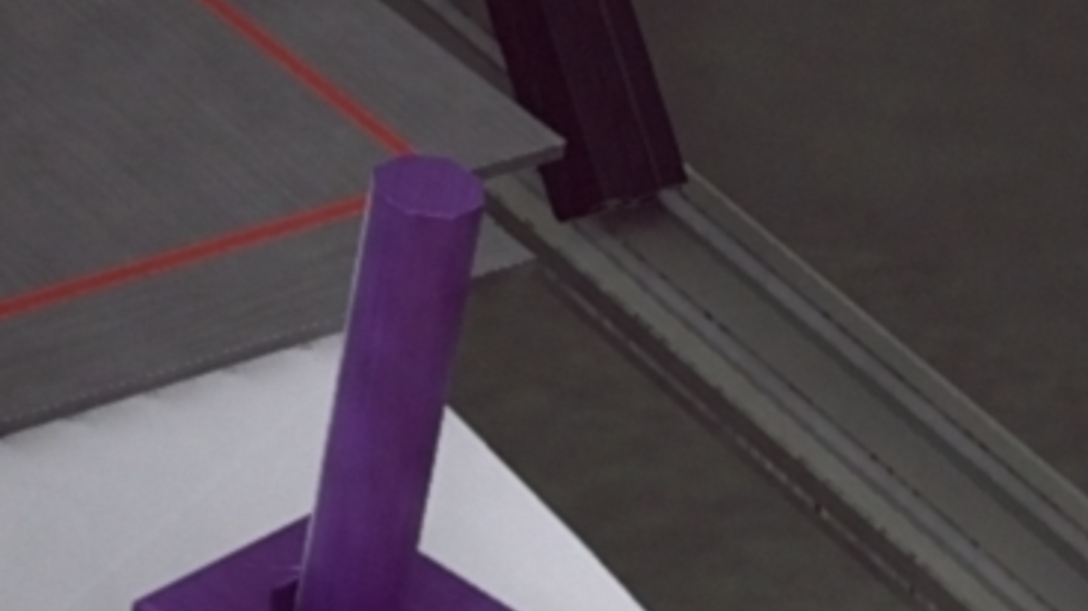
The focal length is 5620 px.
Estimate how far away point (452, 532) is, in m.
0.821
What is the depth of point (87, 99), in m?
0.901
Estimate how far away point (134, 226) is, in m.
0.871
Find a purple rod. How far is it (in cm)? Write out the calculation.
Pixel: (372, 591)
Opposite edges: (332, 394), (444, 415)
Size in the image = sqrt((444 - 332)^2 + (415 - 394)^2) = 114 px
Real size ≈ 1.5 cm
Distance from the camera = focal length * real size / size in the image = 5620 * 1.5 / 114 = 73.9 cm
